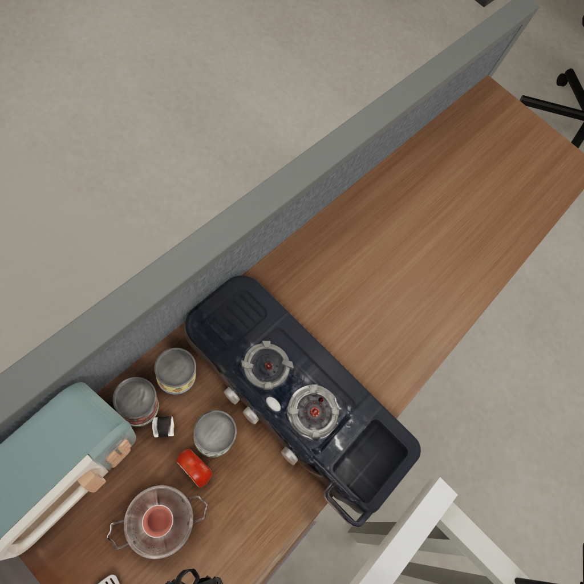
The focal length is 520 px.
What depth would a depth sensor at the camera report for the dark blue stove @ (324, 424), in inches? 33.0 inches
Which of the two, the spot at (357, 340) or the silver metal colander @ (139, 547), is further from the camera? The spot at (357, 340)
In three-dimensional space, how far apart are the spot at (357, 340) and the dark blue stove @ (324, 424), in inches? 7.4 inches
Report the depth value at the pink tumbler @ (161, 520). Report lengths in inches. 30.6 inches
